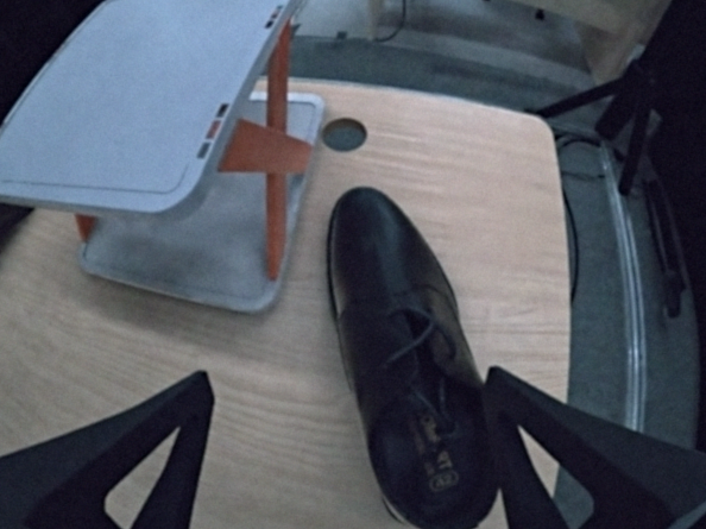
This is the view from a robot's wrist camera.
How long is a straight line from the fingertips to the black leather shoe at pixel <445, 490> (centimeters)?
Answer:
~17.6 cm
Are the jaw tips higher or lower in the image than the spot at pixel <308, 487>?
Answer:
higher
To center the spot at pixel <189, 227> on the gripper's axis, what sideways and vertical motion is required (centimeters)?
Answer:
left: 15.8 cm; down: 2.8 cm
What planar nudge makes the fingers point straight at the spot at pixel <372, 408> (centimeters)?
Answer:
right: 1.3 cm; down: 7.0 cm
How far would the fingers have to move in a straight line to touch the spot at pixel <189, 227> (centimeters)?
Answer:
~28.1 cm
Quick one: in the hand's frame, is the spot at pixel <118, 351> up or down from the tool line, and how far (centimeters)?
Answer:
down: 12.6 cm
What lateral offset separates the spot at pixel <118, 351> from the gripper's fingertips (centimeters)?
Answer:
left: 22.6 cm
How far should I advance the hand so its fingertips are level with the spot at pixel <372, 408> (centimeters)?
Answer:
~5.5 cm
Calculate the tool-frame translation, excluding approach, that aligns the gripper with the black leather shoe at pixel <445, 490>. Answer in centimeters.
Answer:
right: 6.6 cm; down: 15.7 cm
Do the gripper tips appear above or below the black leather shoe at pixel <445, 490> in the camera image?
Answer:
above
